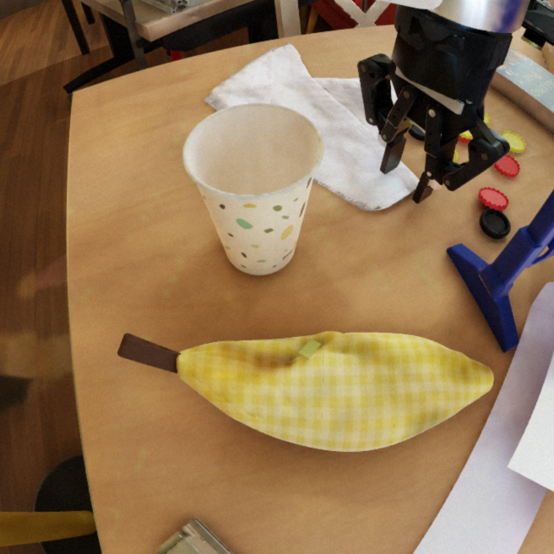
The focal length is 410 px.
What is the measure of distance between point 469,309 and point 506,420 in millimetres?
93

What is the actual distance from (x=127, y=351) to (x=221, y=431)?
9.5 cm

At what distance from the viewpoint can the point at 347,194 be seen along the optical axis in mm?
360

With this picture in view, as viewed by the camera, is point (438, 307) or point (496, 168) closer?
point (438, 307)

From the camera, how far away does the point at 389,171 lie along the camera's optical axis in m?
0.371

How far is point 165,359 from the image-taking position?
219 mm

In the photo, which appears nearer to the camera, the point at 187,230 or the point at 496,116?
the point at 187,230

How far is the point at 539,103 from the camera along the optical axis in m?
0.403

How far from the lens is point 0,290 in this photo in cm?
115.6

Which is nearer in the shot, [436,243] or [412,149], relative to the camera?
[436,243]

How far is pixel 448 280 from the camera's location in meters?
0.318

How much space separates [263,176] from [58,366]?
3.294 ft

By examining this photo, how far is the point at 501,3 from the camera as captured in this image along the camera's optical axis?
0.530ft

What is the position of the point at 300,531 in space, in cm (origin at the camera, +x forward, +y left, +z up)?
(23.0, -1.9, -16.5)

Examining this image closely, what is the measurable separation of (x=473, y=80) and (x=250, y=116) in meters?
0.154

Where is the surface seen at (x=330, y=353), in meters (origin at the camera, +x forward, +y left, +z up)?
(0.241, -0.032, -0.046)

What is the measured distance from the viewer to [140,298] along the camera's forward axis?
315 mm
